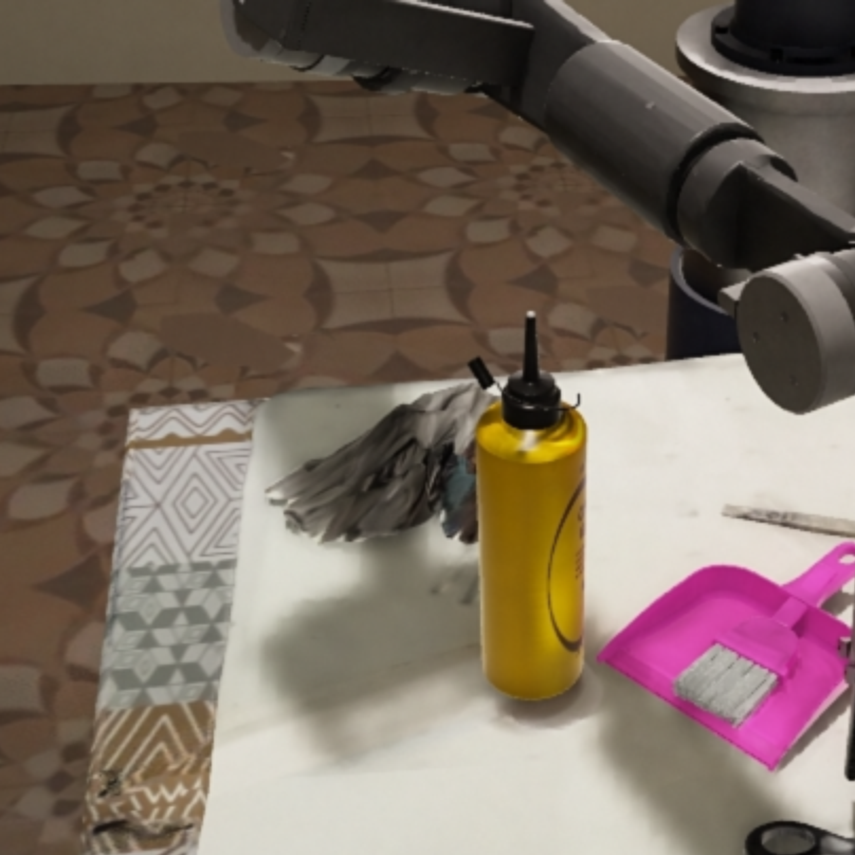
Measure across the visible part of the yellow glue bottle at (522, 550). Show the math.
True size: about 5.9 cm
Edges: (478, 550), (583, 550)
Size in pixels = 583 - 478 = 105 px
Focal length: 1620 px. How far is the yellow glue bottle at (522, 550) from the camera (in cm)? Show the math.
Depth = focal length * true size / size in pixels = 1620 * 5.9 / 105 = 91.0 cm
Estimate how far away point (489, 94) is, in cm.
82.5
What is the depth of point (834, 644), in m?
1.00
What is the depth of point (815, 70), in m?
1.18
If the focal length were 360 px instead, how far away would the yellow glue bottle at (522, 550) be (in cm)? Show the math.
Depth = focal length * true size / size in pixels = 360 * 5.9 / 105 = 20.2 cm
